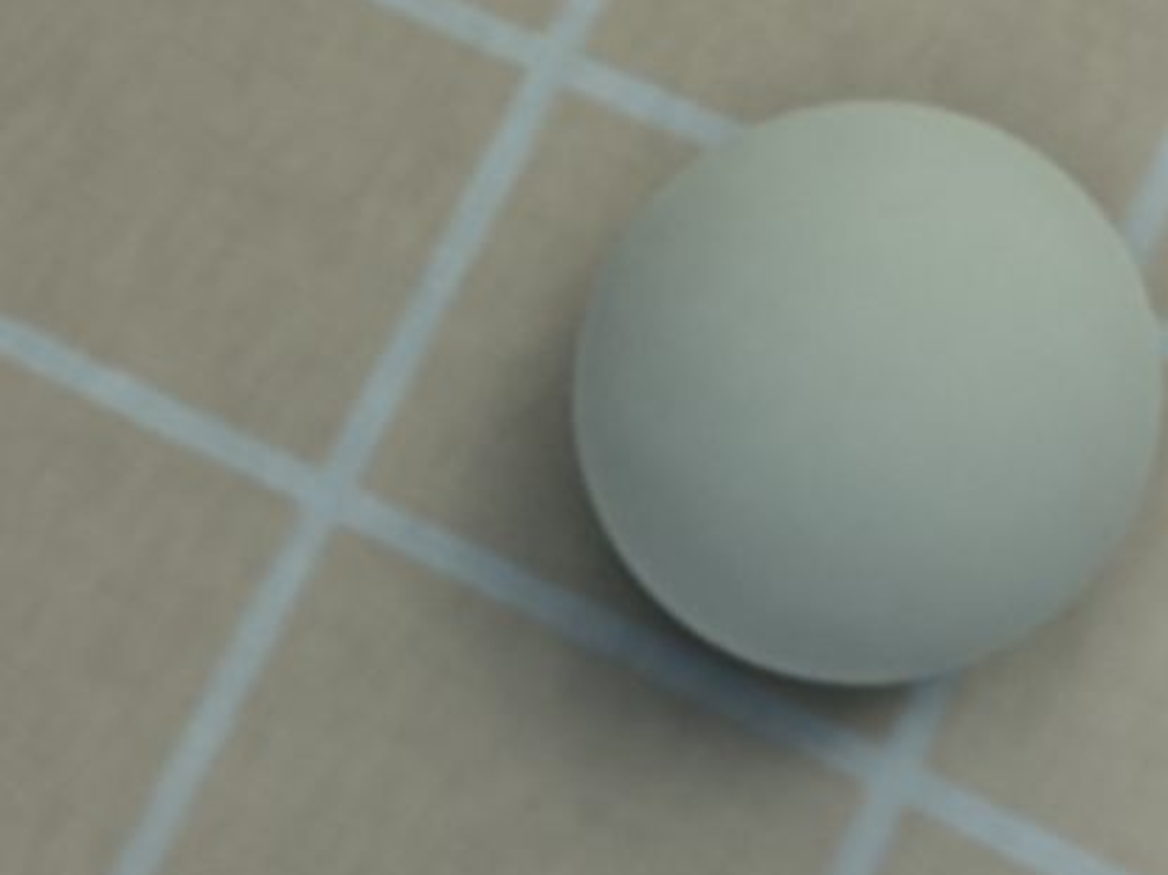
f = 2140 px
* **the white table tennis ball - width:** 38 mm
